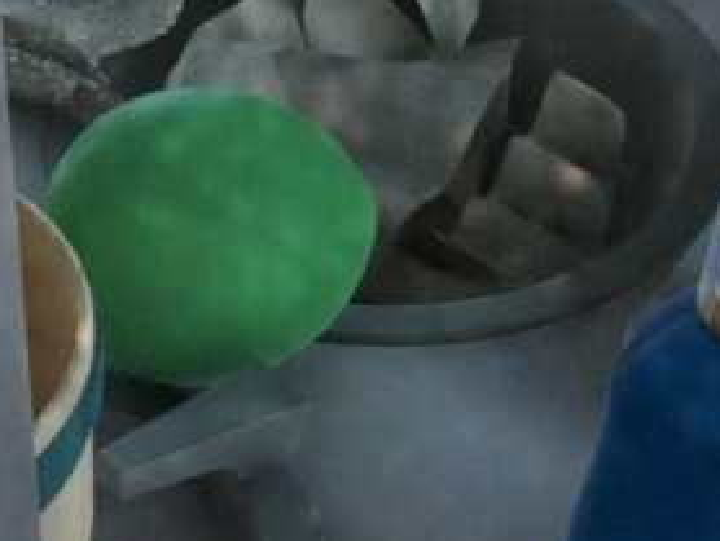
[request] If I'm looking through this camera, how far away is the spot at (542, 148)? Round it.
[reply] 0.97 meters
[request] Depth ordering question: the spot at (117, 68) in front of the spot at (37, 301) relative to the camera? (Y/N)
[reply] N
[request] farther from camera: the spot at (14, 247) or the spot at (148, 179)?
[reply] the spot at (148, 179)
